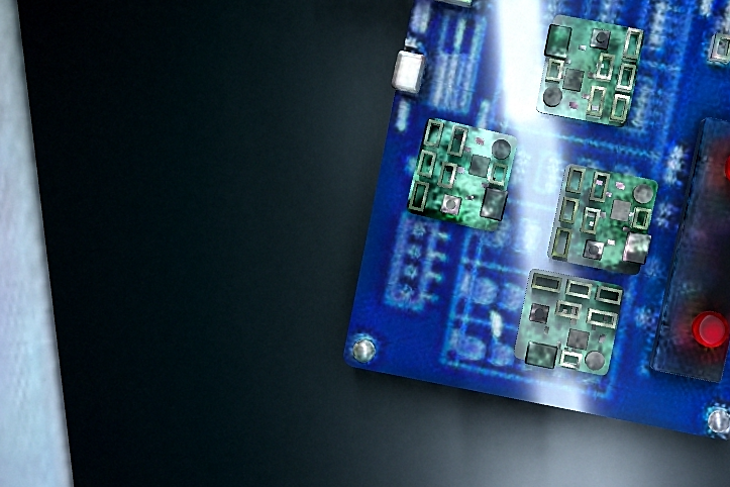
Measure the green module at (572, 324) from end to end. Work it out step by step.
Actual span ≈ 2.4 cm
Opposite edges: (521, 314), (615, 333)
Apparent span = √((615 − 521)² + (333 − 314)²) = 96 px
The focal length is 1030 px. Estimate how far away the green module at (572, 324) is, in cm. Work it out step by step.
Distance from the camera = focal length × actual span / apparent span = 1030 × 2.4 / 96 = 25.8 cm
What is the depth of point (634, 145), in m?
0.26
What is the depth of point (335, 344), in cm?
27.8
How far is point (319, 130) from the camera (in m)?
0.28
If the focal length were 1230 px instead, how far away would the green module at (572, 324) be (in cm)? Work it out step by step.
Distance from the camera = focal length × actual span / apparent span = 1230 × 2.4 / 96 = 30.8 cm
